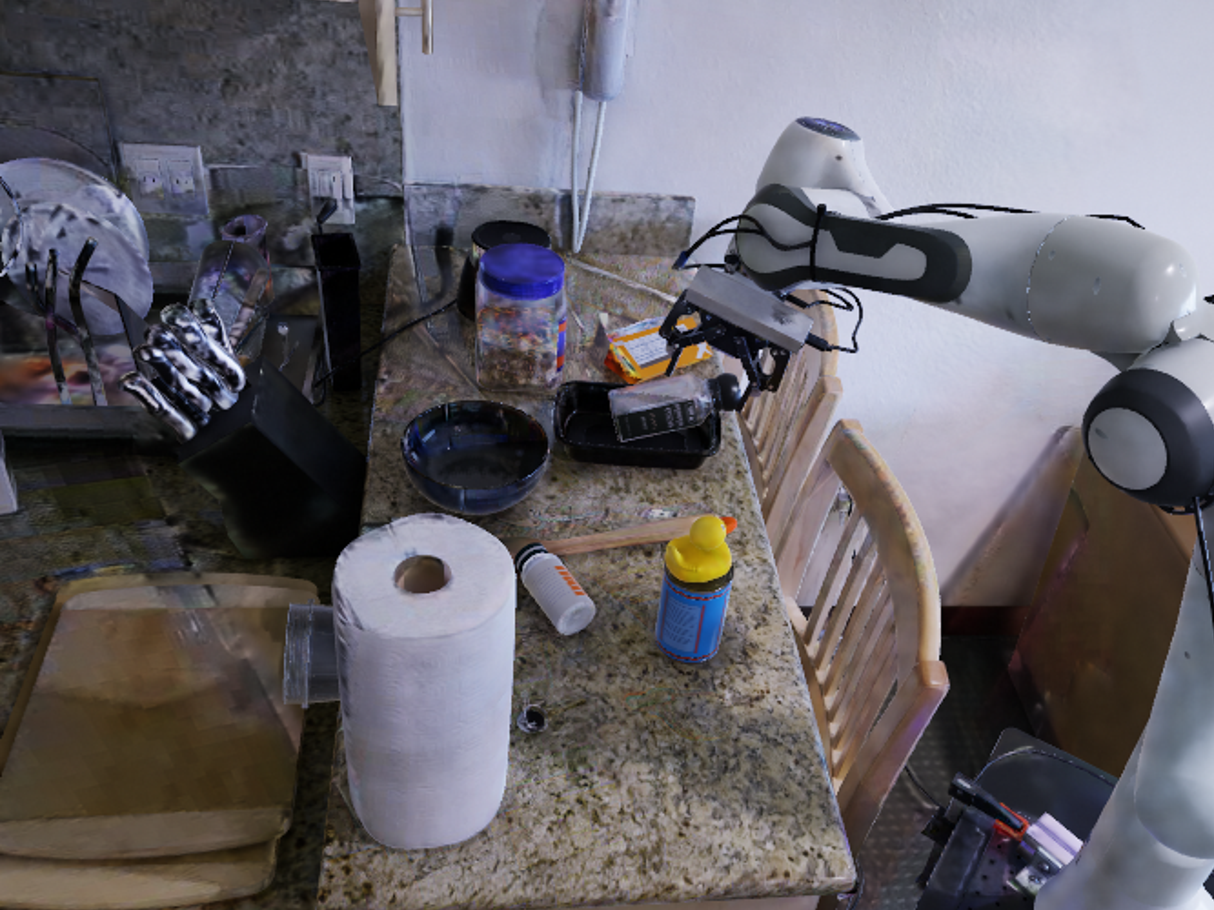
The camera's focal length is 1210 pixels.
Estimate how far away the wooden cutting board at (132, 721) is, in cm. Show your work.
Physical size ≈ 28.6 cm
Endpoints: (21, 721), (305, 721)
Size in the image = 305 - 21 = 284 px
Distance = focal length * physical size / size in the image = 1210 * 28.6 / 284 = 121.9 cm
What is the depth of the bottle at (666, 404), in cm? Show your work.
Physical size ≈ 13.3 cm
Endpoints: (613, 416), (711, 395)
Size in the image = sqrt((711 - 613)^2 + (416 - 395)^2) = 100 px
Distance = focal length * physical size / size in the image = 1210 * 13.3 / 100 = 160.9 cm
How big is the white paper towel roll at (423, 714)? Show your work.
Physical size ≈ 31.3 cm
Endpoints: (423, 513), (423, 848)
Size in the image = 848 - 513 = 335 px
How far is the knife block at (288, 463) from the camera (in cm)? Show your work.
Physical size ≈ 19.0 cm
Endpoints: (225, 527), (331, 422)
Size in the image = sqrt((331 - 225)^2 + (527 - 422)^2) = 149 px
Distance = focal length * physical size / size in the image = 1210 * 19.0 / 149 = 154.3 cm
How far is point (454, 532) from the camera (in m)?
1.044
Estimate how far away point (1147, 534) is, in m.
2.172
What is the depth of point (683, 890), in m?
1.129
